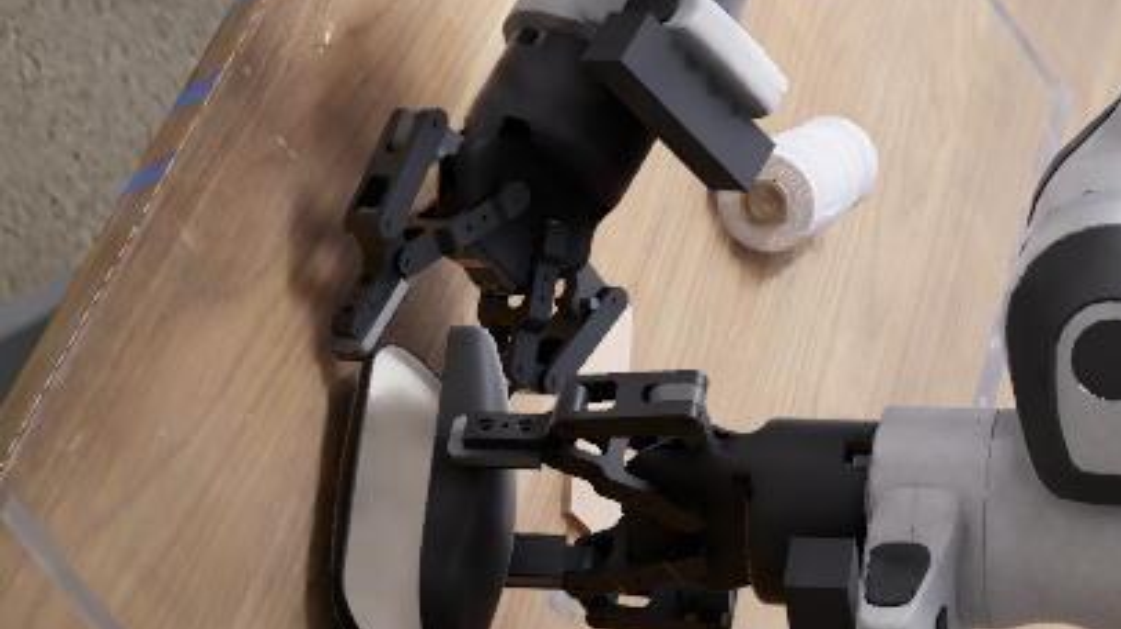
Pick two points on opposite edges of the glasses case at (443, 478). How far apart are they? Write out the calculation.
Real size ≈ 7.1 cm
Edges: (340, 478), (518, 478)
Apparent size = 518 - 340 = 178 px
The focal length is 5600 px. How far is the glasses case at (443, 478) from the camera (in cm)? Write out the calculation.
Depth = focal length * real size / apparent size = 5600 * 7.1 / 178 = 223.4 cm
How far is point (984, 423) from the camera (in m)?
2.203
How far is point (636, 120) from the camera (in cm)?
234.5
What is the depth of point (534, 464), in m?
2.210
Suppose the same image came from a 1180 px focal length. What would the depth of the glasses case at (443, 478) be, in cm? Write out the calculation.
Depth = focal length * real size / apparent size = 1180 * 7.1 / 178 = 47.1 cm
